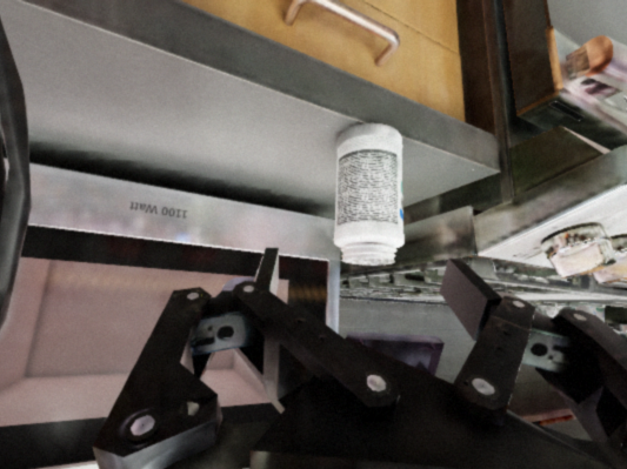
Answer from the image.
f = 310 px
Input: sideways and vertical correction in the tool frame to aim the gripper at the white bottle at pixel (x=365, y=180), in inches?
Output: 0.5 in right / 1.1 in up
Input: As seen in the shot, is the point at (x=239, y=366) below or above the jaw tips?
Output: below
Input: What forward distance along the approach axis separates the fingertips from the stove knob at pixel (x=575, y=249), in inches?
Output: 3.8 in
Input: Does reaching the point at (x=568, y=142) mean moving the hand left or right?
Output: right
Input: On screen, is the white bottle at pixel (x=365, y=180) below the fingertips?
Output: no
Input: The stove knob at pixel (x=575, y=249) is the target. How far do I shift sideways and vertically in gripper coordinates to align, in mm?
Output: 210 mm right / 40 mm down
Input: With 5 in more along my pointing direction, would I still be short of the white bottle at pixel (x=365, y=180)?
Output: no
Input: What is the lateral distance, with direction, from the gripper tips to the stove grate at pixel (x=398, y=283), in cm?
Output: 9.9 cm right
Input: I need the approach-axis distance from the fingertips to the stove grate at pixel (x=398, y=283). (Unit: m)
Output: 0.227 m
